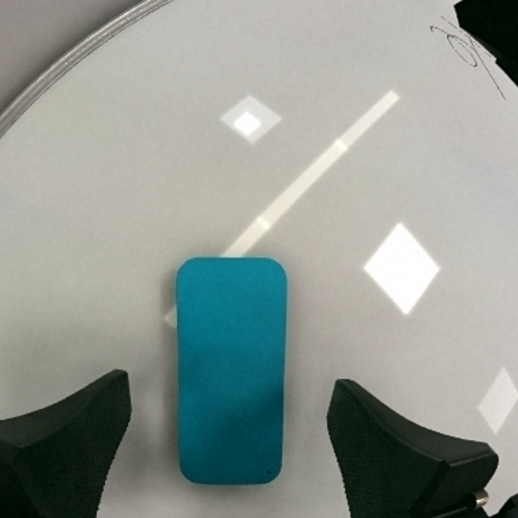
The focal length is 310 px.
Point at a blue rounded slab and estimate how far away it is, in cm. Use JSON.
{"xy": [228, 416], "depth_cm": 13.1}
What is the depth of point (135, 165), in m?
0.150
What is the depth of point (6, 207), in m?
0.148
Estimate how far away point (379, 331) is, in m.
0.150
